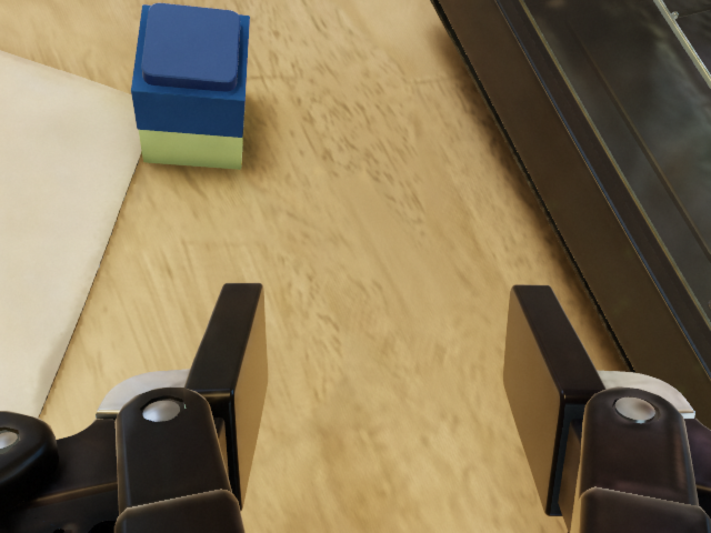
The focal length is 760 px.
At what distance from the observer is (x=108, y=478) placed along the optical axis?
92 mm

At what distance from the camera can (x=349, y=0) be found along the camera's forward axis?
294 millimetres

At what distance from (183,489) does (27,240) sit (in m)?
0.172

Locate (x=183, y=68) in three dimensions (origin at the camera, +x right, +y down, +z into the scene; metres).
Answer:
(-0.049, -0.056, 0.216)

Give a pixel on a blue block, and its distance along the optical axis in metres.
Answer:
(179, 51), 0.218 metres

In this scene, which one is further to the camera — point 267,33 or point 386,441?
point 267,33

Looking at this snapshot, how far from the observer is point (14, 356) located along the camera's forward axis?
21.6cm

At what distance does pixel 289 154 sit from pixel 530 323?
155 millimetres

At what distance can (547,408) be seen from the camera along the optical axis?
0.111 metres

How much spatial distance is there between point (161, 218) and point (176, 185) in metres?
0.013

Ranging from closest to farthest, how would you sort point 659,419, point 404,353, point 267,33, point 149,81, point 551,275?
point 659,419, point 149,81, point 404,353, point 551,275, point 267,33

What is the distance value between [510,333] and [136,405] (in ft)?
0.229

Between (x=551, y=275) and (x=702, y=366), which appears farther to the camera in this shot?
(x=551, y=275)

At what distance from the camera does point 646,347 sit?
21.1cm

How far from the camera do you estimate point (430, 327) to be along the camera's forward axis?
0.243 metres

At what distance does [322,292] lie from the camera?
242mm

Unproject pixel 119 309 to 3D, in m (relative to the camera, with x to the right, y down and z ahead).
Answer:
(-0.071, 0.013, 0.229)

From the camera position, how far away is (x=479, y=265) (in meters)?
0.255
